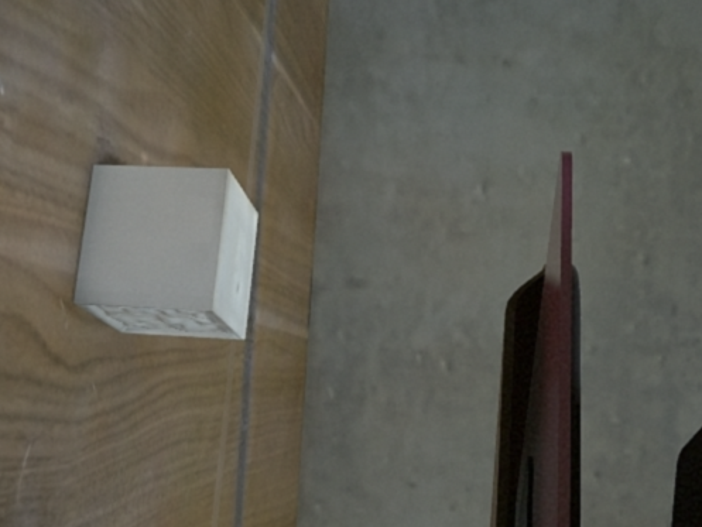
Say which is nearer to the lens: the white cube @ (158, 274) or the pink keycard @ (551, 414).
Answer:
The pink keycard.
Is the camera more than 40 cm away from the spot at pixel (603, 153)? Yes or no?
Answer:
Yes.
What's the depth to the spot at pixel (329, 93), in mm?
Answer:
910 mm.
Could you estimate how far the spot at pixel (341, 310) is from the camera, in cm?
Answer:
88.5 cm.
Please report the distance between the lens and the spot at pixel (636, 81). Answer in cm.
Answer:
88.3 cm.
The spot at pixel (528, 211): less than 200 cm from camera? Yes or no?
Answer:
Yes.
